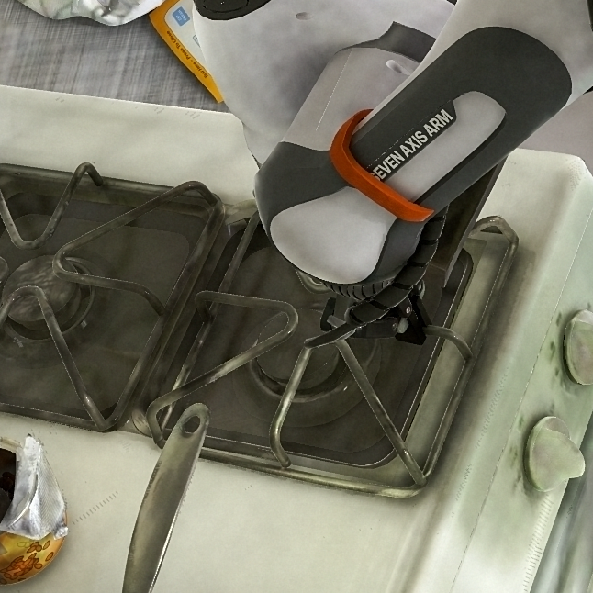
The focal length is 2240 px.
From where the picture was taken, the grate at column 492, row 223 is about 5.1 feet away.
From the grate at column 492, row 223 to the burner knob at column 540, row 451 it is 0.5 feet.
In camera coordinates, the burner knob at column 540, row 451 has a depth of 5.1 feet.
